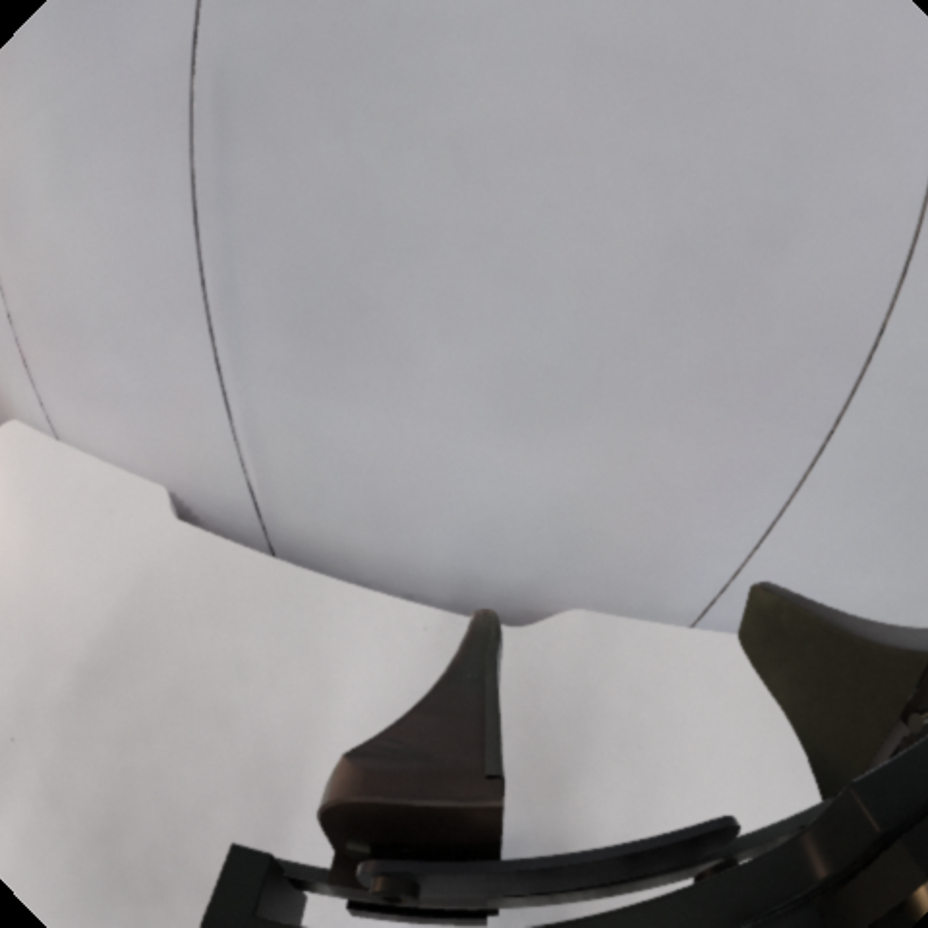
<question>In this wrist-cam shot, is point (132,565) on the left or the right side of the fingers?</question>
<answer>Left.</answer>
<question>How much more forward travel do the fingers need to be level with point (753,200) in millimetres?</question>
<answer>Around 66 mm.</answer>
<question>how far to point (818,482) from gripper tips in each direction
(Unit: millimetres)</question>
<answer>Right by 170 mm, up by 8 mm and forward by 106 mm.</answer>
<question>Along the approach vector, what's the offset from the TCP to point (132,565) in millimetres?</question>
<answer>Around 176 mm.</answer>
<question>Q: in the gripper's own frame, how should the end effector translate to align with point (753,200) in millimetres?</question>
<answer>Right by 78 mm and up by 151 mm.</answer>
